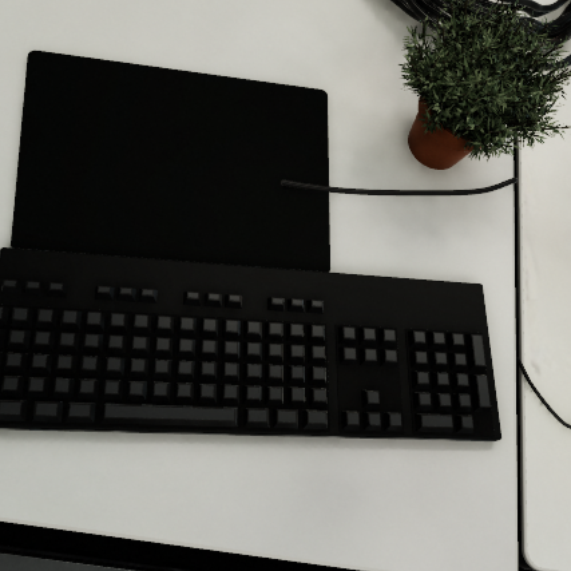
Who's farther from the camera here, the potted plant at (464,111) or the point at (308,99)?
The point at (308,99)
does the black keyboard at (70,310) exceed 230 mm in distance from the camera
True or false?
True
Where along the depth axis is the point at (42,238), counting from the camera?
529 mm
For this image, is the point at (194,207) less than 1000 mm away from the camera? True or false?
True
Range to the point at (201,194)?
580 mm
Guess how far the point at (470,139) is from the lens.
589 mm
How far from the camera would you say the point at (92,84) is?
599 mm
